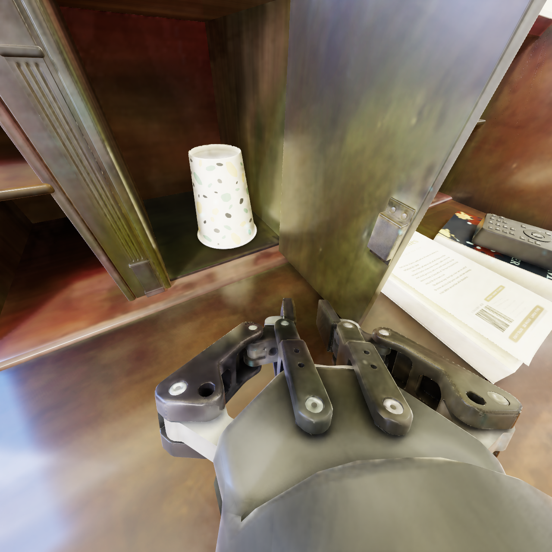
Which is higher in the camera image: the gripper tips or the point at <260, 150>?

the point at <260, 150>

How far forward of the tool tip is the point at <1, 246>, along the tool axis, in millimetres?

106 millimetres

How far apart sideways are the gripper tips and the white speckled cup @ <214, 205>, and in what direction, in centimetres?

left by 9.5 centimetres

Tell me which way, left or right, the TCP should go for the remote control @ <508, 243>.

right

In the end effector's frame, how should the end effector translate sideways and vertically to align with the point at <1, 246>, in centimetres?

left by 34.8 centimetres and up by 3.4 centimetres

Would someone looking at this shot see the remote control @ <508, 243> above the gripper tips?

yes

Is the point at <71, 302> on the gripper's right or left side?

left

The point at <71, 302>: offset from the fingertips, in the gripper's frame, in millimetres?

left by 243 millimetres, down by 19 millimetres and forward by 63 millimetres

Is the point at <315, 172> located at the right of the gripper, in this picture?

yes

